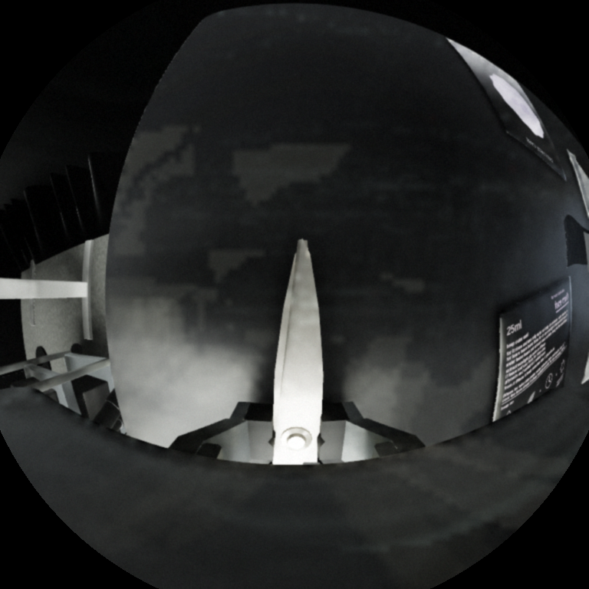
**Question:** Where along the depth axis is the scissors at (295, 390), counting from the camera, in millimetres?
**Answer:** It's 69 millimetres away.

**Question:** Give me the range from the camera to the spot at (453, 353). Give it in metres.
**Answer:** Approximately 0.090 metres.

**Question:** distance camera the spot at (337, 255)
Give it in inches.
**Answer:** Depth: 3.6 inches.

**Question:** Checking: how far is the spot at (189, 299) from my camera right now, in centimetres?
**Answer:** 9.1 centimetres.

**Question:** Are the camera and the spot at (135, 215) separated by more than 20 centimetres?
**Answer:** no

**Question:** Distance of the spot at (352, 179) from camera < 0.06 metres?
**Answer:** no

